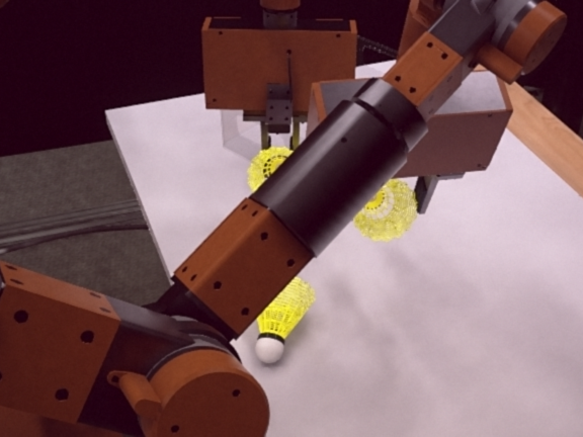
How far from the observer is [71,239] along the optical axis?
6.486 ft

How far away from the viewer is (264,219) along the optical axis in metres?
0.530

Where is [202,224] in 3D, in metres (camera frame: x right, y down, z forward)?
(-0.102, 0.006, 1.019)

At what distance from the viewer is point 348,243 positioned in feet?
3.247

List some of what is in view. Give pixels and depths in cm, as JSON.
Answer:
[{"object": "yellow shuttlecock", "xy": [378, 197], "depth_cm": 89.1}]

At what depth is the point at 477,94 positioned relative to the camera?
2.314ft

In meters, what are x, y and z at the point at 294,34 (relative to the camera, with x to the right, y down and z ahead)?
(0.003, -0.187, 0.897)

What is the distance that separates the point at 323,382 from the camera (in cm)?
82.5

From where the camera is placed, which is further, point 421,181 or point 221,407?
point 421,181

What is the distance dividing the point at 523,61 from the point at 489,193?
1.704 ft

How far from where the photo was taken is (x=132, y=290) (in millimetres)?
1841

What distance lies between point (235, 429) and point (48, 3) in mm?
1760

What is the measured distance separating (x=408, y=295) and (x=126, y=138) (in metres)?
0.456

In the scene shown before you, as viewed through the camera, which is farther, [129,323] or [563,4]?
[563,4]

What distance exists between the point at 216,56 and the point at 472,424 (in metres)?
0.443

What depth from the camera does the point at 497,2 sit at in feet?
1.825

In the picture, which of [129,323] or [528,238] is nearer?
[129,323]

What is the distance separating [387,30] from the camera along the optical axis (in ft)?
7.442
